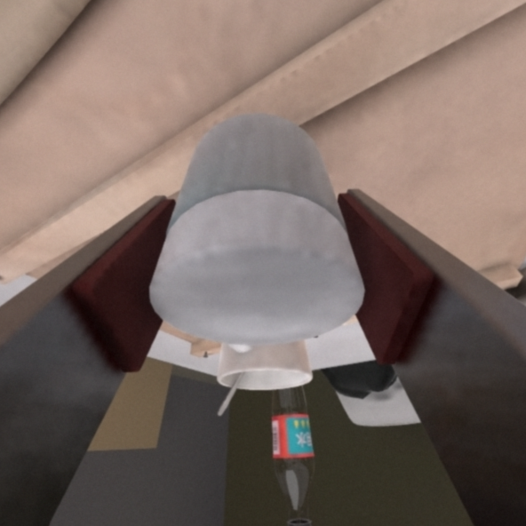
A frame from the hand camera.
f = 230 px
- end effector lateral offset to the clear water bottle located at <288, 471> (metres; count right as positive): 0.035
- remaining stroke from the fingertips to the clear water bottle located at <288, 471> (metres): 0.039
